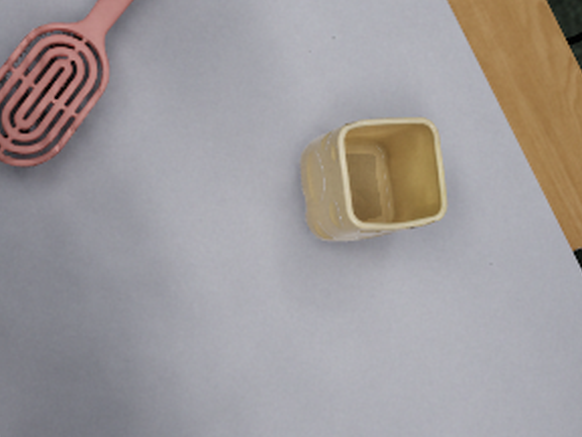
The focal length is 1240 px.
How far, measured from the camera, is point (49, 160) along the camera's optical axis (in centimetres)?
97.1

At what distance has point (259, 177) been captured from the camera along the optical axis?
3.336 feet

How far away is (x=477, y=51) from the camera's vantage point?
1.102 meters

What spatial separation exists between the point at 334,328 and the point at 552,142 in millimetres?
268

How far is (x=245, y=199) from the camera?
101.2cm

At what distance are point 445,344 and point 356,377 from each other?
0.272 feet

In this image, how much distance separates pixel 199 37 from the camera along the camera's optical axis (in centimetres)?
101.3

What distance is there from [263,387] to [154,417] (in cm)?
9.2

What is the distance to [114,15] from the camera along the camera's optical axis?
967 millimetres

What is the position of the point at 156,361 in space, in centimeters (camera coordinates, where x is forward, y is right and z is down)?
(98.1, -10.6, 11.3)

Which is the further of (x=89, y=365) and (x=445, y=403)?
(x=445, y=403)

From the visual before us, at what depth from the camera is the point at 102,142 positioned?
983 millimetres

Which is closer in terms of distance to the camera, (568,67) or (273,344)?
(273,344)

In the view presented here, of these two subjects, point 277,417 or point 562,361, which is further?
point 562,361

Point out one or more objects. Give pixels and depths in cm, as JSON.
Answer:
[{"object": "beige ceramic cup", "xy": [370, 187], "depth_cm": 103.5}]

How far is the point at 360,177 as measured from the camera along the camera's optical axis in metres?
1.034

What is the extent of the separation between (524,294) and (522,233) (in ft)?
0.170

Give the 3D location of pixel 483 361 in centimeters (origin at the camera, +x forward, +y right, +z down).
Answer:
(105.7, 16.2, 12.0)
